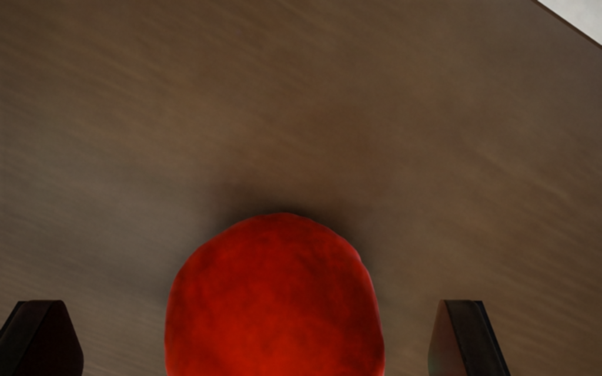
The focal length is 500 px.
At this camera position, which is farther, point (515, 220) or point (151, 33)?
point (515, 220)

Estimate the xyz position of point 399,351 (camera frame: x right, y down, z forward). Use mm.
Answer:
(31, 52, 157)

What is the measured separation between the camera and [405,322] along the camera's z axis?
0.150 meters

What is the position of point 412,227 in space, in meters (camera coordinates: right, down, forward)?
(0.029, 0.010, 0.129)

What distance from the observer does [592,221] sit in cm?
12.7

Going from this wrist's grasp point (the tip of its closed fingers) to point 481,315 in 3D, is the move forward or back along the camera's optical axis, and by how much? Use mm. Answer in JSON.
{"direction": "back", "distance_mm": 17}

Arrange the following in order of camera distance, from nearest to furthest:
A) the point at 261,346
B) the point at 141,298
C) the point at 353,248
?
the point at 261,346
the point at 353,248
the point at 141,298

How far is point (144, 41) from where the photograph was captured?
0.104 metres

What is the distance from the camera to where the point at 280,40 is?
10.3 centimetres

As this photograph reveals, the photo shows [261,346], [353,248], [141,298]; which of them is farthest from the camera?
[141,298]

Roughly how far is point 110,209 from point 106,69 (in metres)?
0.039

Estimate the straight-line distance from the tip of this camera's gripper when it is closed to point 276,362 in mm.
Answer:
18

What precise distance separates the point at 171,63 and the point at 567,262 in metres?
0.114

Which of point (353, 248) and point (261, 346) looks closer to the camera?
point (261, 346)

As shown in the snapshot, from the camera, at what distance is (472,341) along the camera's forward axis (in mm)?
85

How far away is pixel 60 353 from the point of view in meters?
0.094

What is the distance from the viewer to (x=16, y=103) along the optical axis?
0.112m

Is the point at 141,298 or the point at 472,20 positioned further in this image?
the point at 141,298

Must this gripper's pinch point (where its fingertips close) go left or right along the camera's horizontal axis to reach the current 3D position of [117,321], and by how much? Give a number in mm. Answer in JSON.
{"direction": "left", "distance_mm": 47}

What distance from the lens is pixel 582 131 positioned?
0.113 meters

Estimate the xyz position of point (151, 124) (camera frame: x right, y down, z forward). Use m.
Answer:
(-0.034, -0.015, 0.115)

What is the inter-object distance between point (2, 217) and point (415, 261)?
4.36 inches

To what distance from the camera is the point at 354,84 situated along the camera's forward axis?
4.25 inches

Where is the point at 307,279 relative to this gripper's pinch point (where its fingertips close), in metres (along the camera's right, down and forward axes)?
(0.011, -0.006, -0.010)

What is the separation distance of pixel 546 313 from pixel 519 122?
0.066 metres

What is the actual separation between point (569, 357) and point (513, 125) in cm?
8.9
